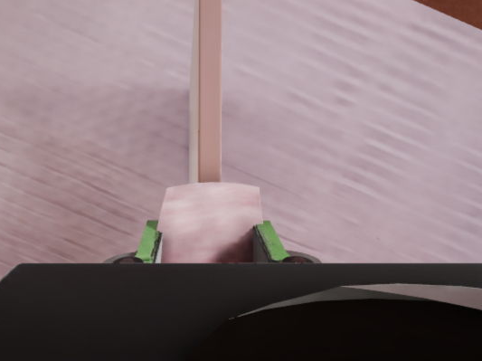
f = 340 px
Report the distance the brown wooden board at x=207, y=25 lies ahead of the fingertips along the gripper's heading. Use inches. A rough figure will do.
Answer:
1 inch
Which way, up or down in its own camera frame, should the end effector shift to point directly at the brown wooden board at x=207, y=25?
Answer:
up
